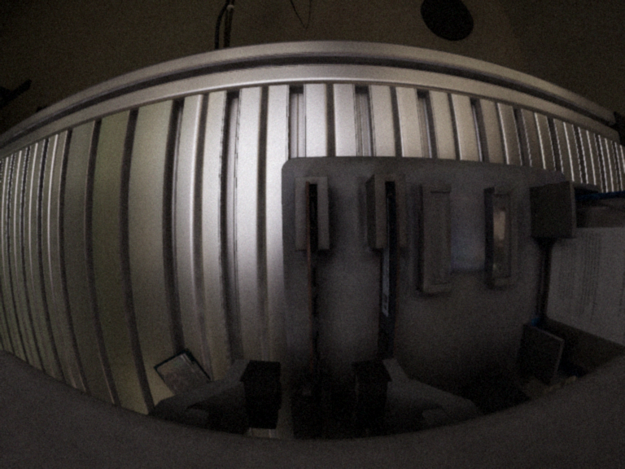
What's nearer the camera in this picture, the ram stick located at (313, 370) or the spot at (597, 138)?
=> the ram stick located at (313, 370)
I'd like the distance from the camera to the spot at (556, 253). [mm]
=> 125 mm
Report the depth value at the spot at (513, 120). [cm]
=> 14.7 cm
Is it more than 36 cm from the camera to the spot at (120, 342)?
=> no
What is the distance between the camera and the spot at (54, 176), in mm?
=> 156 mm
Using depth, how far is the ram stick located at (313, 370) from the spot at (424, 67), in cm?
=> 20.5 cm
